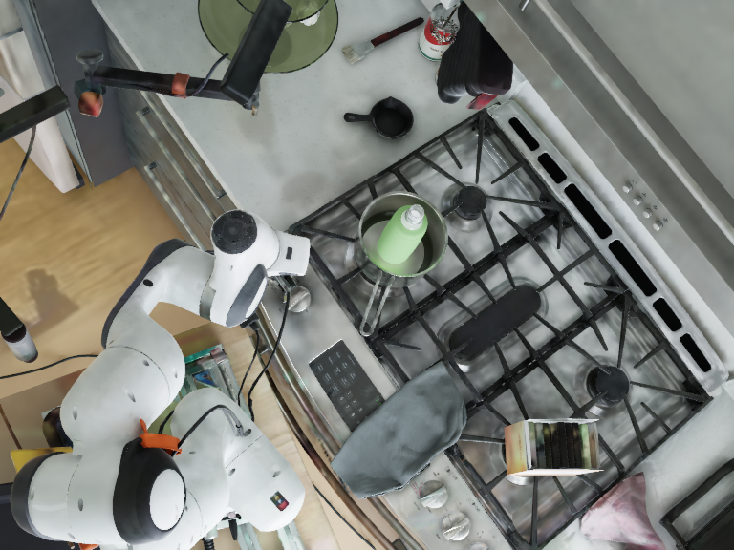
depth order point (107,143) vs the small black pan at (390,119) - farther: point (107,143)
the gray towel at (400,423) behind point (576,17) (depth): 0.61 metres
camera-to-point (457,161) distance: 1.73 metres
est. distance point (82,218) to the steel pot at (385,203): 1.28 metres
